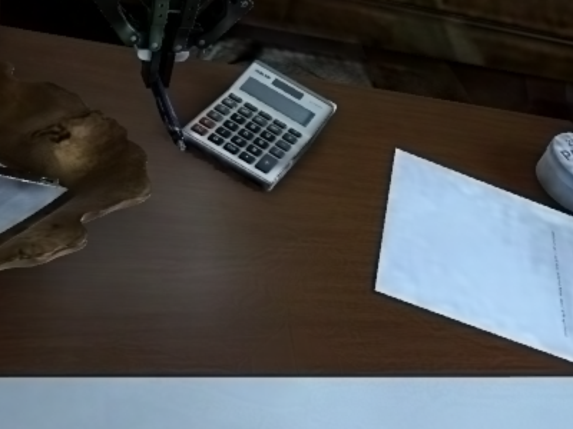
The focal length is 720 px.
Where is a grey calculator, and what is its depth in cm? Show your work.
Pixel: (255, 120)
Endpoints: (219, 98), (306, 150)
Apparent size = √((306 − 219)² + (150 − 98)²) = 101 px
True size ≈ 10.3 cm
Depth = focal length × true size / apparent size = 720 × 10.3 / 101 = 73.4 cm
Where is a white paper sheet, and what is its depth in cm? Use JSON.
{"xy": [566, 302], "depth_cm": 70.6}
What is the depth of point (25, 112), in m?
0.59
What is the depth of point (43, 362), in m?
0.48
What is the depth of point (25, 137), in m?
0.57
